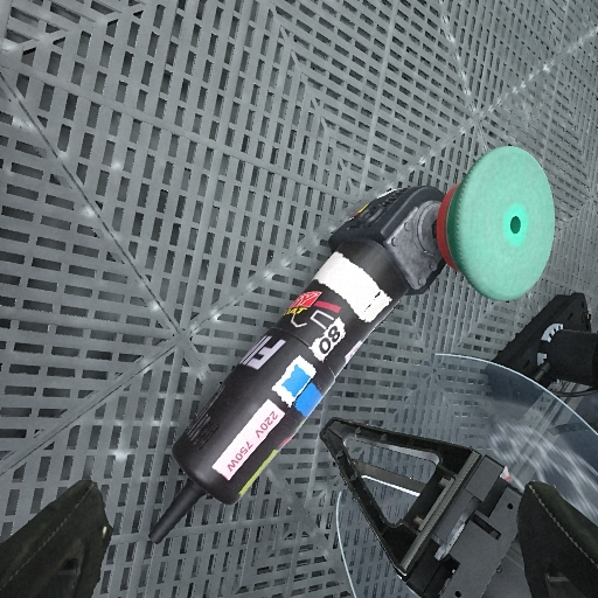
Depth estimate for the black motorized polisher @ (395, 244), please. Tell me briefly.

It's roughly 0.324m from the lens.

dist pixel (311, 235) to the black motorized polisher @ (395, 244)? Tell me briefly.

Close to 0.080m.

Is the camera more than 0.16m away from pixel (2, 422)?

yes

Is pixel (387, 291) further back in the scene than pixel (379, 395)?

no

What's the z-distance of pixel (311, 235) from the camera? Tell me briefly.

Around 0.374m.

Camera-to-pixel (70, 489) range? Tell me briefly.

Estimated at 0.090m.

